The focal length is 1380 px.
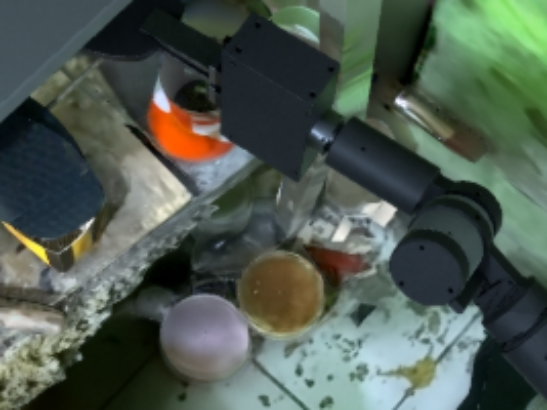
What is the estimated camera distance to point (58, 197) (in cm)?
110.9

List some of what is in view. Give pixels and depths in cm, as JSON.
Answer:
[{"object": "reddish-brown scrap", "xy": [349, 269], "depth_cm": 193.1}]

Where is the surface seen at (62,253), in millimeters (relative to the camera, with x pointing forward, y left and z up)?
(1290, 198, -45)

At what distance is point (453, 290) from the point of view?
1.038 m

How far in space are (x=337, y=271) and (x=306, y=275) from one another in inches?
3.00

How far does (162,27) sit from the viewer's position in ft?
3.780

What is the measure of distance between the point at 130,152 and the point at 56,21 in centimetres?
63.0

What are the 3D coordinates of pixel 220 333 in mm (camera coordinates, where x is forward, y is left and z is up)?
(1833, 71, -171)

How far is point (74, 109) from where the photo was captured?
1402 millimetres

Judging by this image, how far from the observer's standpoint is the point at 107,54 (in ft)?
3.759

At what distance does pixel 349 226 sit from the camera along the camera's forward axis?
196.0 cm

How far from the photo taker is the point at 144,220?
136.2 cm

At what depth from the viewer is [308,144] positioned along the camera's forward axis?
3.701 feet
